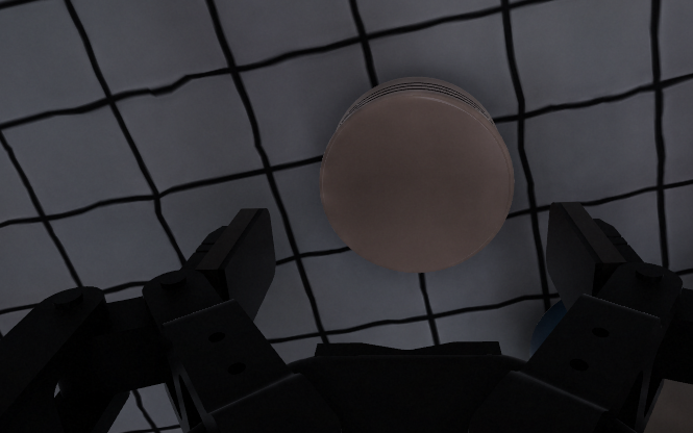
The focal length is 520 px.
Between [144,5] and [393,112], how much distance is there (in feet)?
0.307

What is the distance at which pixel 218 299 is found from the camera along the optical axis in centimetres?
10.4

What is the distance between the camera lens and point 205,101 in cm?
19.1

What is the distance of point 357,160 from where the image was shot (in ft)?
0.541

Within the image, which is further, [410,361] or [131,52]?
[131,52]

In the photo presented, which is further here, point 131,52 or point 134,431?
point 134,431

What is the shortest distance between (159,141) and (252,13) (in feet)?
0.197

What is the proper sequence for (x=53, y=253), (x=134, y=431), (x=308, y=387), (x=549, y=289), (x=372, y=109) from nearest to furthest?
(x=308, y=387), (x=372, y=109), (x=549, y=289), (x=53, y=253), (x=134, y=431)

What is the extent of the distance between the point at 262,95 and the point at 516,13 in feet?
0.300

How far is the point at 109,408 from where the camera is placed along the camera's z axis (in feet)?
0.359

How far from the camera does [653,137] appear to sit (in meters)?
0.175

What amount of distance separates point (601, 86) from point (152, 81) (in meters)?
0.156

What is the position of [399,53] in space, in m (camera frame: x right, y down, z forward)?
(0.018, -0.056, 0.175)

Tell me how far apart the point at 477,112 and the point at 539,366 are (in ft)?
0.324

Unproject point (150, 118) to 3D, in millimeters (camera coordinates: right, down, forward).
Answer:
(-71, -36, 197)

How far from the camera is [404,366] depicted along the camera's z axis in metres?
0.083

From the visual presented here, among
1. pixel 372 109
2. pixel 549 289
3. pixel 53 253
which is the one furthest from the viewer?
pixel 53 253

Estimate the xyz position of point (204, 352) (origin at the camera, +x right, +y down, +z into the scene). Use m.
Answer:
(-0.021, 0.020, 0.081)

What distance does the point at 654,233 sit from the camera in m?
0.191

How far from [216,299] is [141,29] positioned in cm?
12.1

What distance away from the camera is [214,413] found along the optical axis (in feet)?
0.219

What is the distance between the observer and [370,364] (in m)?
0.084

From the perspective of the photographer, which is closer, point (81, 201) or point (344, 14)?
point (344, 14)
